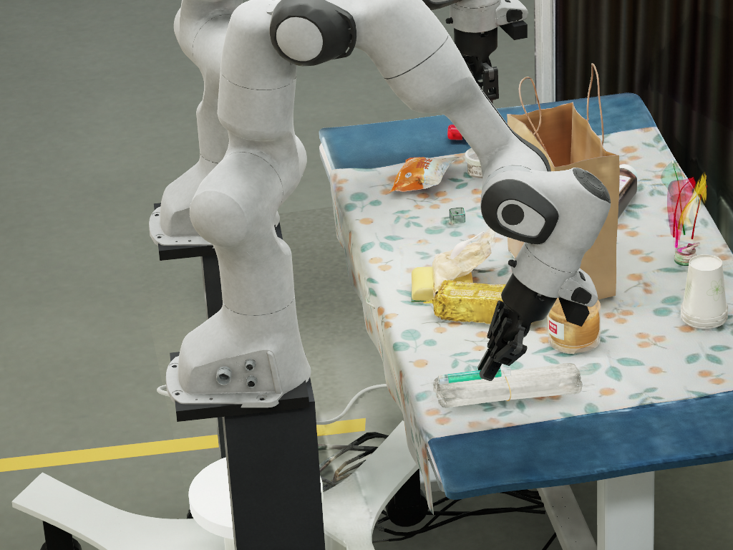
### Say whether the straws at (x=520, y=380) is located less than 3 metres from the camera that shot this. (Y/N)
N

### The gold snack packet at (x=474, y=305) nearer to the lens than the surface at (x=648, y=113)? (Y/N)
Y

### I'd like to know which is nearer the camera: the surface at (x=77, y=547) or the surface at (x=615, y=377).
surface at (x=615, y=377)

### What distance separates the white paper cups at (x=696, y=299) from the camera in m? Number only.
3.93

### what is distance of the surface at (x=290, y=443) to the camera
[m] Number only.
3.86

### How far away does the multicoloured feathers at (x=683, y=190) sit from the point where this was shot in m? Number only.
4.05

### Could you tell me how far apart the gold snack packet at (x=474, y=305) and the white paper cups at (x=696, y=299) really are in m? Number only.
0.35

